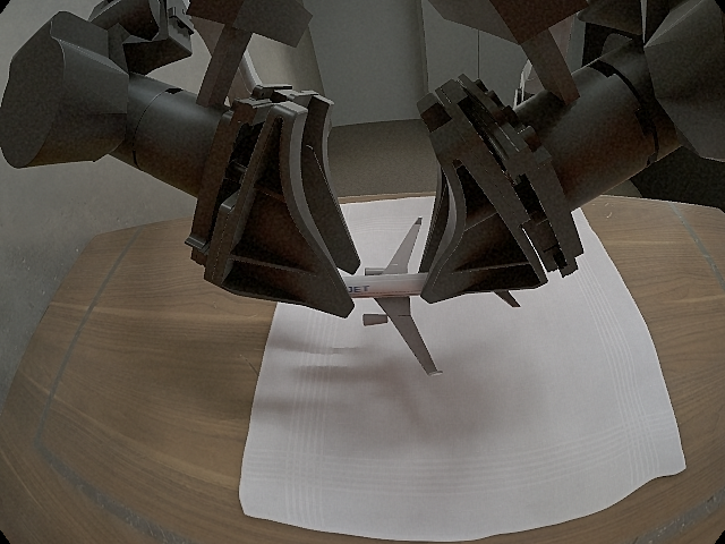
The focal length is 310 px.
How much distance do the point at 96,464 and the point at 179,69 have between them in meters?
1.182

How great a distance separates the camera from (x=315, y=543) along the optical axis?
0.171m

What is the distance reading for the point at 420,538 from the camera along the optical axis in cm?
16.4

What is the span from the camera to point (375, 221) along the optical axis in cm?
39.7

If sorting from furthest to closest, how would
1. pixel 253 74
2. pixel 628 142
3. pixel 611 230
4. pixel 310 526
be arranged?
pixel 253 74 → pixel 611 230 → pixel 310 526 → pixel 628 142

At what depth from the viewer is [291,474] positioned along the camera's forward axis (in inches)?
8.32

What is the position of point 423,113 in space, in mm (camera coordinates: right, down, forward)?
(27, -71, 124)

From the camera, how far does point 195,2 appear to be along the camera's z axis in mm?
75

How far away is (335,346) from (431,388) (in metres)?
0.099

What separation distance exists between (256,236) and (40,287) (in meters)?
0.708

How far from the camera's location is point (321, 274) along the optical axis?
0.165 meters

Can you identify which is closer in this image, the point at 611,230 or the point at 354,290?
the point at 354,290

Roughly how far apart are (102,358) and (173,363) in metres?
0.153

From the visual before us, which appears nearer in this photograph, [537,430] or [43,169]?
[537,430]

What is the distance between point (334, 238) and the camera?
209 mm

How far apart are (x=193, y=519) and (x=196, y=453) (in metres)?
0.068

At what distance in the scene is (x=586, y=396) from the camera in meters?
0.209

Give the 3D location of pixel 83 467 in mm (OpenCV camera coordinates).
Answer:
(-343, 240, 207)

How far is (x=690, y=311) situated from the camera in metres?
0.225

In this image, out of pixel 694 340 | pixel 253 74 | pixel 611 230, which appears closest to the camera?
pixel 694 340

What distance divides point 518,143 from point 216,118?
13.9 centimetres

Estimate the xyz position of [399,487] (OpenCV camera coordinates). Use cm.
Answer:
(2.8, 16.6, 19.5)

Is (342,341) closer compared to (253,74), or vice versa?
(342,341)
